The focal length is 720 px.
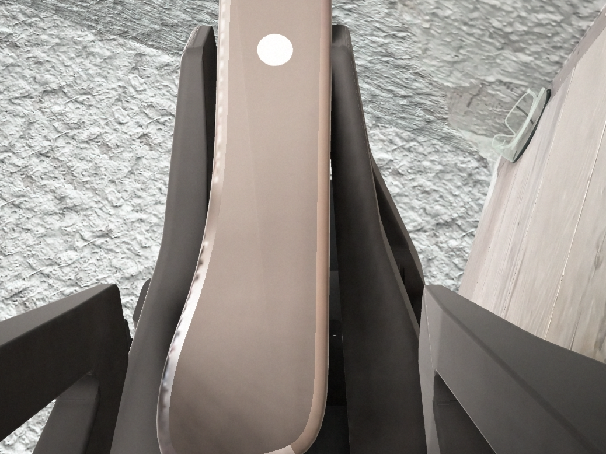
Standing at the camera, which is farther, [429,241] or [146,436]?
[429,241]

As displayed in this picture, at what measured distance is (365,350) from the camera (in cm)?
12.5

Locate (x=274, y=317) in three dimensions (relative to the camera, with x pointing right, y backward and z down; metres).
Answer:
(-0.004, -0.101, 0.013)

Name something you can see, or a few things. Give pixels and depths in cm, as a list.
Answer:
- kitchen knife (227,334): 10.0 cm
- clear safety glasses (536,97): 100.2 cm

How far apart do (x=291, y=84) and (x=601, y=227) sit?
48.6 centimetres

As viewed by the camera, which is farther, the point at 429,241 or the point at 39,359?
the point at 429,241

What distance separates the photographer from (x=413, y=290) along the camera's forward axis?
17.1 cm

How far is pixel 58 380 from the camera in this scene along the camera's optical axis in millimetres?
86

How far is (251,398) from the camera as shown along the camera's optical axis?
9.7 centimetres

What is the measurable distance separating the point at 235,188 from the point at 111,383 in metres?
0.034

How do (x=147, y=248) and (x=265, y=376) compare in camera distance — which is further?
(x=147, y=248)

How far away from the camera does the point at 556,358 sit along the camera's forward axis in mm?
67

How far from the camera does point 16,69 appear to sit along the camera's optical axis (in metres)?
1.429

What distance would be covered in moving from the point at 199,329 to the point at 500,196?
1.103m

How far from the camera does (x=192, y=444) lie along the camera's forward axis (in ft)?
0.313

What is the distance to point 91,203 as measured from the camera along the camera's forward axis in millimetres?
1335

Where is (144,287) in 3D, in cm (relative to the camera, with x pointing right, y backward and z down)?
(-4.1, -18.6, 1.6)

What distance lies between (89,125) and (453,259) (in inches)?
28.99
